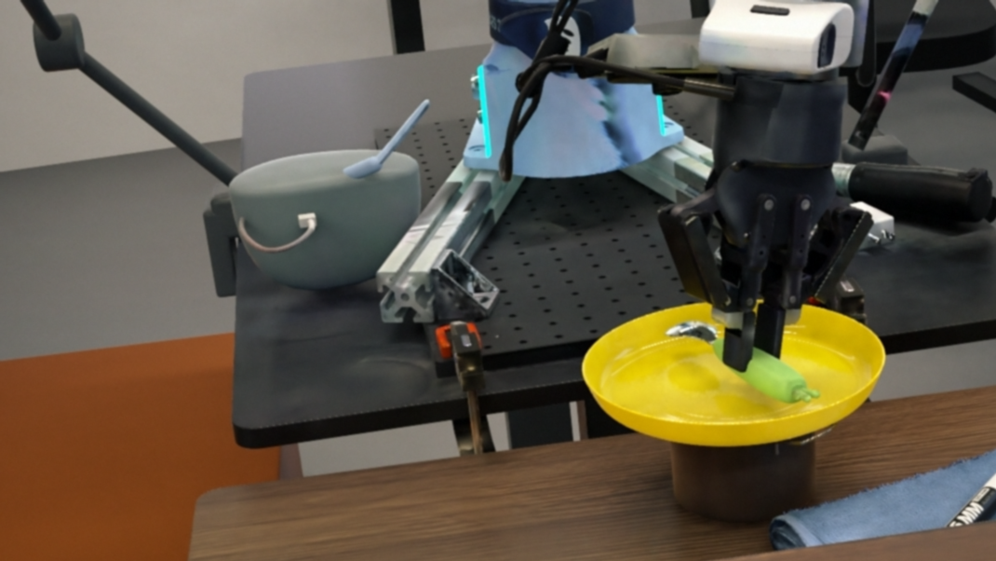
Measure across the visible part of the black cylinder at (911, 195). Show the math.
Actual size ≈ 3.8 cm
Opposite edges: (910, 213), (913, 166)
Apparent size = √((913 - 910)² + (213 - 166)²) = 47 px
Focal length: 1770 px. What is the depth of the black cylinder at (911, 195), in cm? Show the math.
Distance = focal length × actual size / apparent size = 1770 × 3.8 / 47 = 143.1 cm
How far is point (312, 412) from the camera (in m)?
1.19
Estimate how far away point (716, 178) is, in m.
1.02
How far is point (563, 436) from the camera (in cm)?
220.5
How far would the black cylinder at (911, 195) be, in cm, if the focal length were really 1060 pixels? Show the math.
Distance = focal length × actual size / apparent size = 1060 × 3.8 / 47 = 85.7 cm
